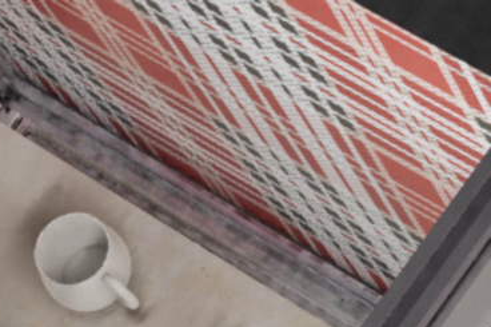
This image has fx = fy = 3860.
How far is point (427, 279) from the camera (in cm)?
300.6
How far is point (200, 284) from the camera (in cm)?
417.9
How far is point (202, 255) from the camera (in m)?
4.191
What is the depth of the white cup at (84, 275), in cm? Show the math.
True size ≈ 10.8 cm
Edges: (73, 212), (91, 310)
Size in the image = sqrt((91 - 73)^2 + (310 - 212)^2) = 100 px
Distance from the camera = focal length * true size / size in the image = 3860 * 10.8 / 100 = 416.9 cm
